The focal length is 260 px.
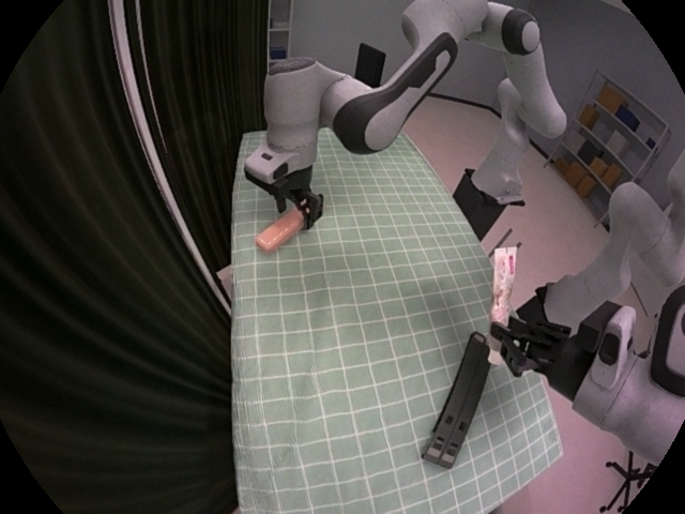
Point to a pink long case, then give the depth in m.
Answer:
(272, 236), 0.533 m

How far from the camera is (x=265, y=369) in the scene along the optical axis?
1.290 ft

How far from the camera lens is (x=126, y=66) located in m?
0.160

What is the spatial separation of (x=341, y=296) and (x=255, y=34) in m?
0.887

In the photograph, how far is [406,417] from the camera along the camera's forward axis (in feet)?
1.221

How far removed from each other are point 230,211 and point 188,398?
94.9 centimetres

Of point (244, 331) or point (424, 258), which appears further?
point (424, 258)

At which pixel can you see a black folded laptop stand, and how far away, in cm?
[475, 373], 41.2 cm

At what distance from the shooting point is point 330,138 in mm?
848

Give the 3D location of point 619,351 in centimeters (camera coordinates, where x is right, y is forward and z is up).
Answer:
(26.0, 13.3, -8.9)

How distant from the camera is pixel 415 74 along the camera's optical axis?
292mm

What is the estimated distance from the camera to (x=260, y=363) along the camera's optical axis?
15.70 inches

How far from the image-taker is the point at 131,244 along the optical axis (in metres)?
0.206

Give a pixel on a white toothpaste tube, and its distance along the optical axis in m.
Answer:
[500, 284], 0.323 m

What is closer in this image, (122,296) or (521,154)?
(122,296)

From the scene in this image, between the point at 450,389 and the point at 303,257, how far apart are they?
390 millimetres

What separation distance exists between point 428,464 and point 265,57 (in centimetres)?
122.6

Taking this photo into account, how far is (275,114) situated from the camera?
0.333m

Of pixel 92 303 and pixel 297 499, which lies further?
pixel 297 499

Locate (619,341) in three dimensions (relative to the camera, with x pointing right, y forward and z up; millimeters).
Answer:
(258, 135, -78)
